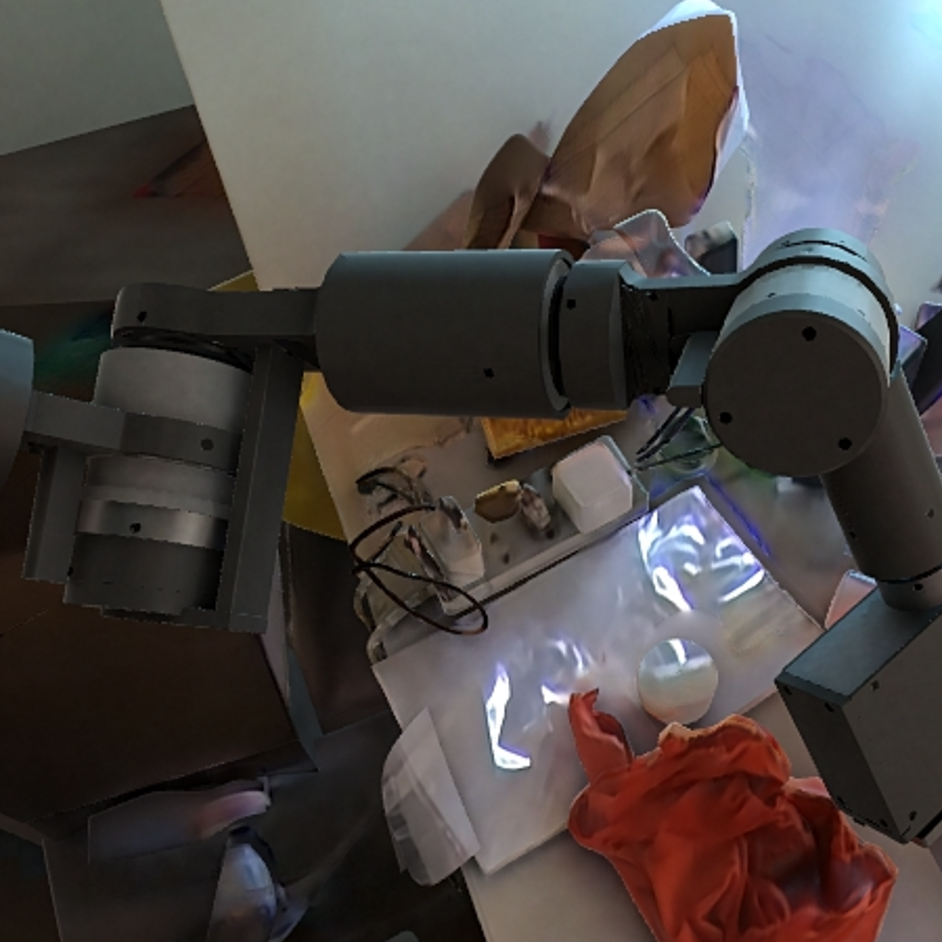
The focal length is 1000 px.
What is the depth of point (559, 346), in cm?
36.7
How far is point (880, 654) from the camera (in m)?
0.424
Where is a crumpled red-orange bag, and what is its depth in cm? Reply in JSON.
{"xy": [767, 838], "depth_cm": 52.6}
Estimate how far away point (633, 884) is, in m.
0.550
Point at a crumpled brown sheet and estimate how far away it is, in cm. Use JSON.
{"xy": [641, 141], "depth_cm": 76.0}
